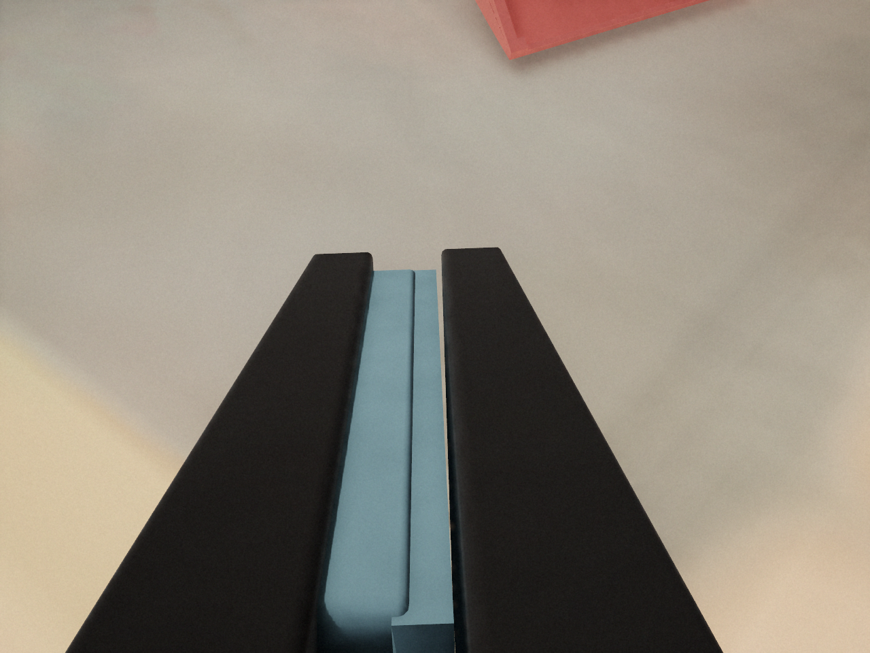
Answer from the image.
(1) Do I correct left or right to get aligned with pixel (567, 1)?
Solution: right
(2) Is the gripper lined up with pixel (529, 45) to within 1 centimeter? Reply YES or NO.
Solution: NO
(3) Sideways move to line up with pixel (626, 20), please. I need it in centimeters.
Solution: right by 4.1
(4) For alignment with pixel (626, 20), how much vertical motion in the tool frame does the gripper need, in centimeters?
Solution: up by 2.4
(5) Tell me the distance from the viewpoint to pixel (626, 20). I need it in centimeters. Number only.
Solution: 18.6
(6) In the hand cam, gripper up or down to aim squarely at pixel (567, 1)?
Solution: up
